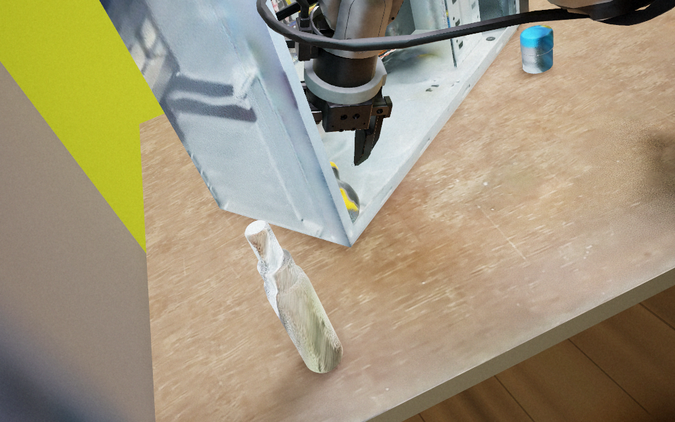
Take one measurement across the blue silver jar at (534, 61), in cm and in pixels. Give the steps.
Physical span ~ 3.1 cm
Edge pixels: (522, 63), (552, 59)
Span in the image = sqrt((552 - 522)**2 + (63 - 59)**2) = 30 px
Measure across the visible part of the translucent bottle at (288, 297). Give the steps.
Physical span ~ 2.7 cm
Edge pixels: (272, 306), (312, 286)
Span in the image = sqrt((312 - 272)**2 + (306 - 286)**2) = 45 px
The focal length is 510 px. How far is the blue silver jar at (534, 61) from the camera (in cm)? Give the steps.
Distance from the camera = focal length * physical span / span in the image = 510 * 3.1 / 30 = 52.7 cm
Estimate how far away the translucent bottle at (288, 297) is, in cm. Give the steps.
Distance from the camera = focal length * physical span / span in the image = 510 * 2.7 / 45 = 30.6 cm
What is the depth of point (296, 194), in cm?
43.1
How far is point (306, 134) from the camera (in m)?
0.367
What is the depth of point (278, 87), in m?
0.348
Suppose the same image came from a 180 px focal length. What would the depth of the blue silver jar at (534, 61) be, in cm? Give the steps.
Distance from the camera = focal length * physical span / span in the image = 180 * 3.1 / 30 = 18.6 cm
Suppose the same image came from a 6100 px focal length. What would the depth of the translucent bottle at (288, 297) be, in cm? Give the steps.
Distance from the camera = focal length * physical span / span in the image = 6100 * 2.7 / 45 = 366.0 cm
